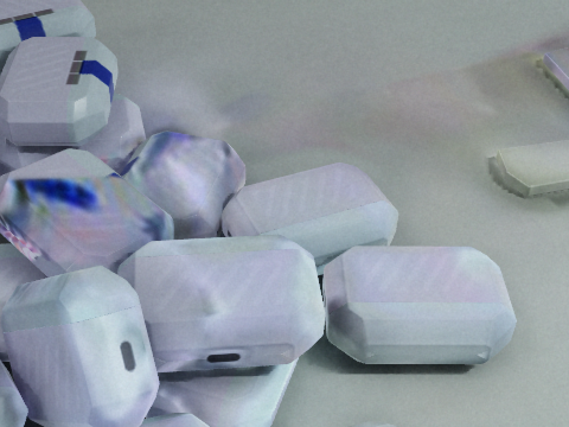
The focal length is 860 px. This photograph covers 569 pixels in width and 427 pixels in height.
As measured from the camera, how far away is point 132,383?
0.692 ft

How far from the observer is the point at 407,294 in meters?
0.267

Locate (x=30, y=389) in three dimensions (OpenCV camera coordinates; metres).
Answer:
(-0.071, 0.049, 0.237)

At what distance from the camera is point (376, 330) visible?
0.850 feet

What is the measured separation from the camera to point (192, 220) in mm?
293

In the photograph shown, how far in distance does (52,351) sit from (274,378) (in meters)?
0.063

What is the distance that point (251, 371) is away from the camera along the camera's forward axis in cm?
24.2

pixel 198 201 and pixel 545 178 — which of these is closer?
pixel 198 201

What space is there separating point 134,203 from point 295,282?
0.065 meters

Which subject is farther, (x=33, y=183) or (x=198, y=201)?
(x=198, y=201)

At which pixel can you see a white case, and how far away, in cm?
(65,361), 21.6 cm

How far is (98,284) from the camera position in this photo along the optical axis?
0.215m

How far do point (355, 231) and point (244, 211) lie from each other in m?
0.038

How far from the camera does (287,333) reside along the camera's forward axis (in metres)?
0.232

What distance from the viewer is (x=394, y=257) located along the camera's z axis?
0.918 feet

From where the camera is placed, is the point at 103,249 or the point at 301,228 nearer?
the point at 103,249

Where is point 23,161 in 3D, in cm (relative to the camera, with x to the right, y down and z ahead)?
(-9.8, -1.9, 31.9)

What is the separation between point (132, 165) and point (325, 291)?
8.9cm
